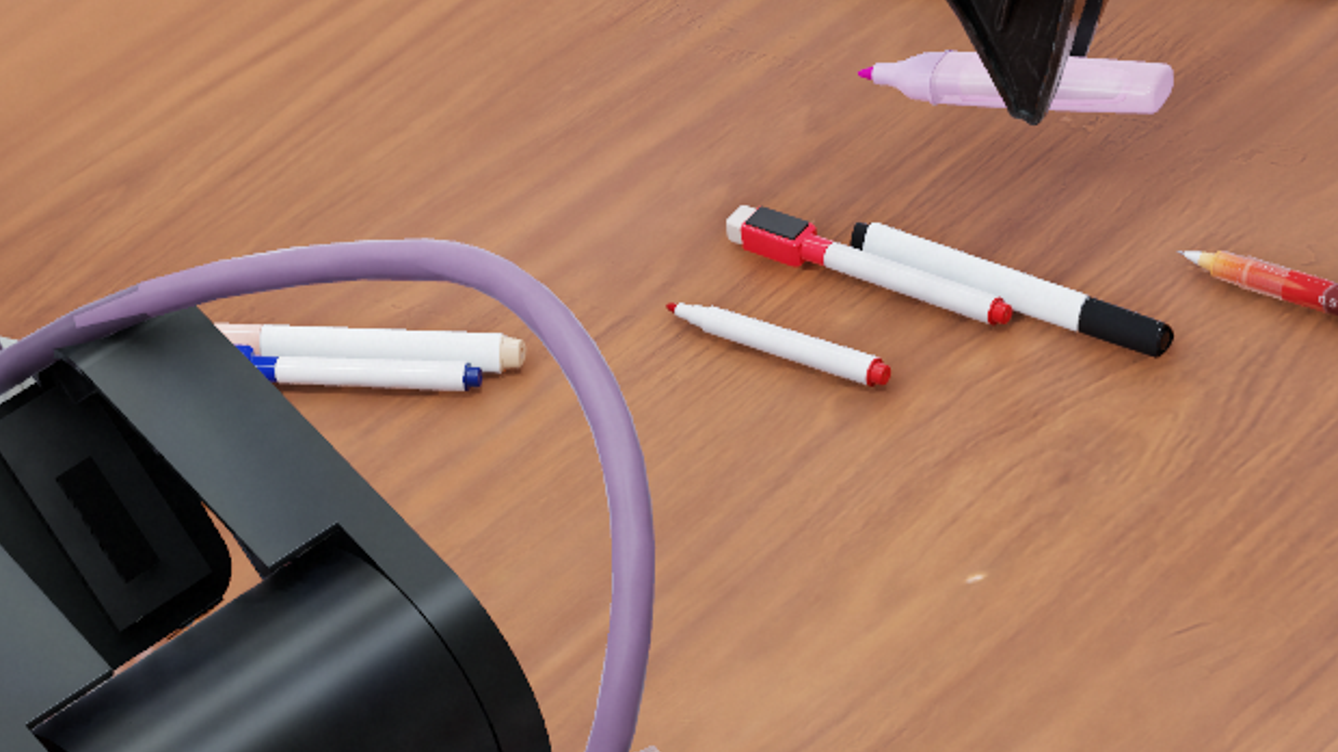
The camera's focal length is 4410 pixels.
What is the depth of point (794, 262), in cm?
152.1
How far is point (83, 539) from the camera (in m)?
0.836
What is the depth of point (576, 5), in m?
1.668
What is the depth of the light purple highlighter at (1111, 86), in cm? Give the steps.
Physical size ≈ 3.6 cm
Edges: (1061, 83), (1171, 90)
Size in the image = √((1171 − 1061)² + (90 − 83)²) = 110 px
Distance from the camera = focal length × physical size / size in the image = 4410 × 3.6 / 110 = 144.3 cm
